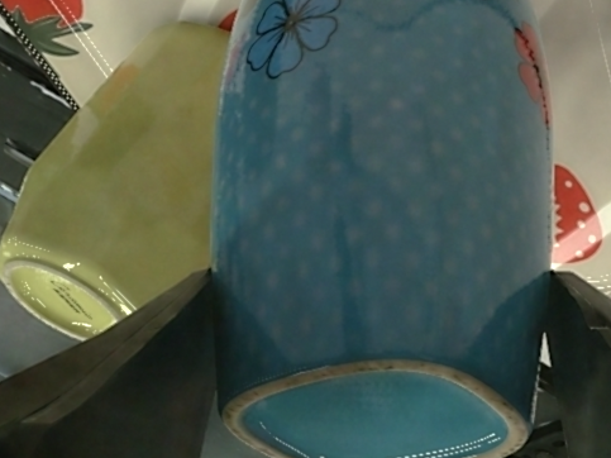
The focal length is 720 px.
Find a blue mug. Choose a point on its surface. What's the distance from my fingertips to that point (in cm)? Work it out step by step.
Where the fingertips would meet: at (382, 262), depth ≈ 14.3 cm
Blue mug: at (353, 216), depth ≈ 12.0 cm
Ahead = object depth − fingertip depth = 12.0 − 14.3 = -2.3 cm
Right of the fingertips ≈ -0.4 cm
Down from the fingertips ≈ -1.1 cm
Straight-line distance = √(ahead² + right² + down²) = √((-2.3)² + (-0.4)² + (-1.1)²) = 2.6 cm
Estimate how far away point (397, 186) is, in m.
0.12
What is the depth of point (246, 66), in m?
0.15
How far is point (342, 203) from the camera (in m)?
0.12
